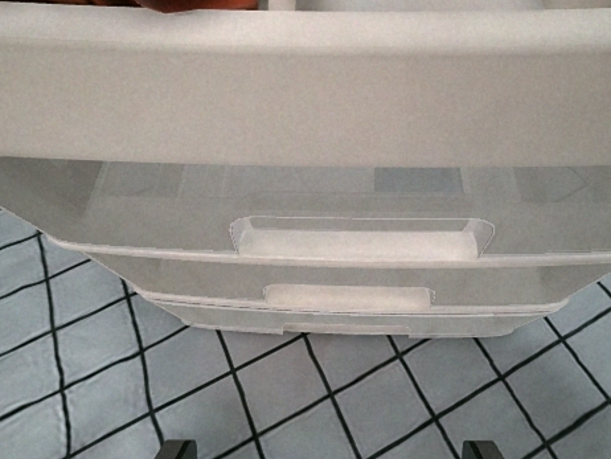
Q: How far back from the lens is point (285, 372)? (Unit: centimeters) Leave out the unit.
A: 23.1
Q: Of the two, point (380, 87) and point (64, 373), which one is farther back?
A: point (64, 373)
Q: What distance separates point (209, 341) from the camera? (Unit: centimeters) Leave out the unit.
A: 24.0
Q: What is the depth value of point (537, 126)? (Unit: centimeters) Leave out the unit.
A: 5.8
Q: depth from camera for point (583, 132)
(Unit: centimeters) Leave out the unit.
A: 5.9
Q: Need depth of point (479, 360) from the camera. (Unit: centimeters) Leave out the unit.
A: 22.2
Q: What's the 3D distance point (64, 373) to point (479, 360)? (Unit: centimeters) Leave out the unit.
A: 25.7
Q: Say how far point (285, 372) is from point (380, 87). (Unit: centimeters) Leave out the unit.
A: 20.9
